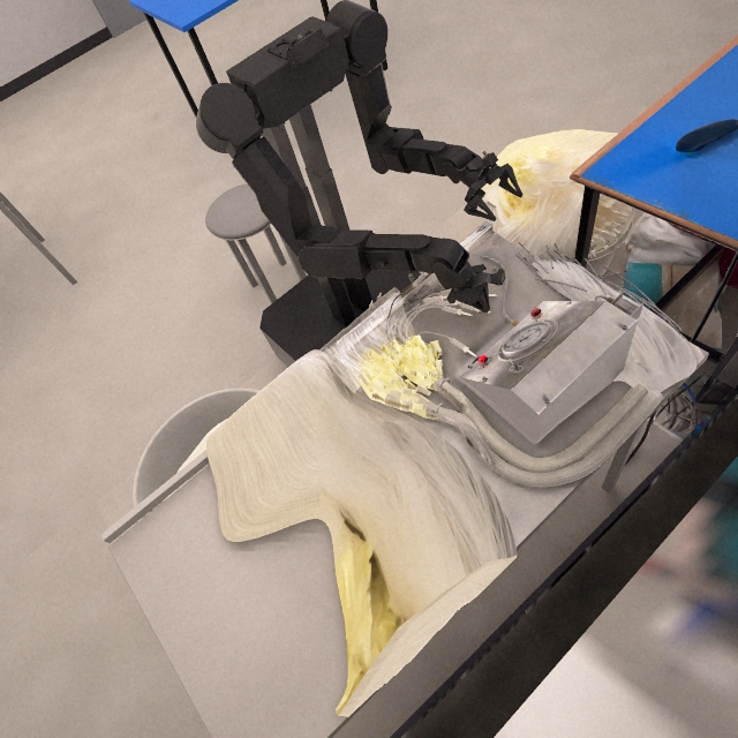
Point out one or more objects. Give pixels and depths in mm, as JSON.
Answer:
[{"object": "metal pressure tester", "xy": [574, 355], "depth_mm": 982}]

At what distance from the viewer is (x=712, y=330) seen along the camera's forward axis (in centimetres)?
179.3

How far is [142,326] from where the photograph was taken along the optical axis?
2.68m

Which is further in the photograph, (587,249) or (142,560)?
(587,249)

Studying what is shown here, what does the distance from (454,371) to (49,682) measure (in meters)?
1.75

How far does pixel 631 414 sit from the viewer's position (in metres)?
1.08

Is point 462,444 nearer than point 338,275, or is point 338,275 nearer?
point 462,444

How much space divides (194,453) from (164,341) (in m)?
0.99

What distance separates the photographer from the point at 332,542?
1051mm

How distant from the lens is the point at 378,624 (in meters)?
0.97

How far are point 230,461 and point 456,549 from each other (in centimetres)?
52.2

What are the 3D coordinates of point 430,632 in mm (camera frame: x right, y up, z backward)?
(102, -436, -906)

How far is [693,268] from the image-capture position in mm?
1853

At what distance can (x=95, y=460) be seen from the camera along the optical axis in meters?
2.30

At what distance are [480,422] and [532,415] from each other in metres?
0.18

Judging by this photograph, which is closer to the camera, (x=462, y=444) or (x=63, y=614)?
(x=462, y=444)

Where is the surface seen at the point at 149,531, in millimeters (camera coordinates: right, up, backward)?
(-475, -350, -1184)

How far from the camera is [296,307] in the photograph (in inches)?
87.24
